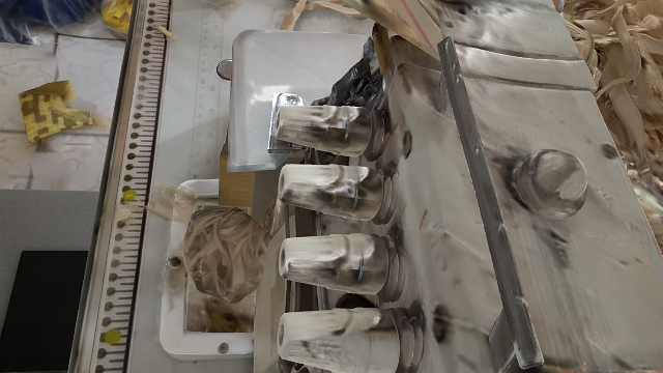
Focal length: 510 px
The real-world distance between the long beige strap at <300, 6> and the yellow checked cloth at <45, 113> is approximately 37.4 inches.
The camera is separated from the spot at <564, 273> by 7.0 inches.
The spot at <232, 80> is at a depth of 13.2 inches.
